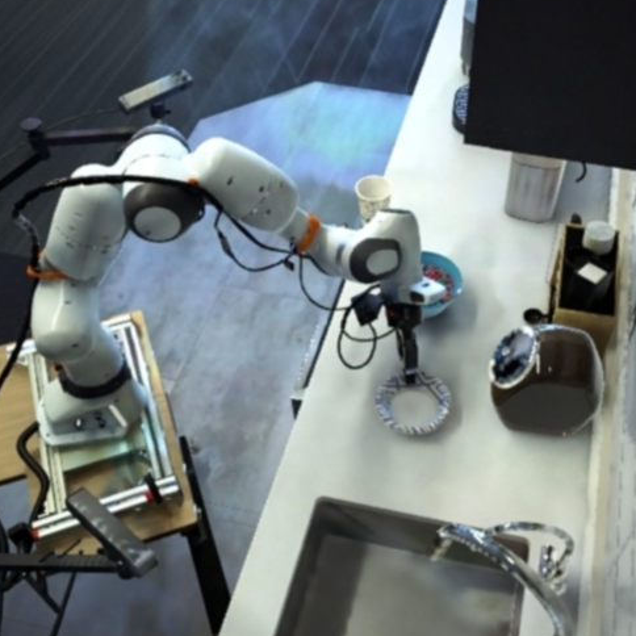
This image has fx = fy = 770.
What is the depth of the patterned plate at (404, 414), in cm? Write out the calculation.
Physical size ≈ 15.4 cm
Edge pixels: (374, 402), (451, 402)
Apparent size = 451 - 374 = 77 px
Depth = focal length × physical size / apparent size = 770 × 15.4 / 77 = 154.0 cm
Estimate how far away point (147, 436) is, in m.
1.650
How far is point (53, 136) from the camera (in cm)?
172.6
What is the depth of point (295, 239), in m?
1.454
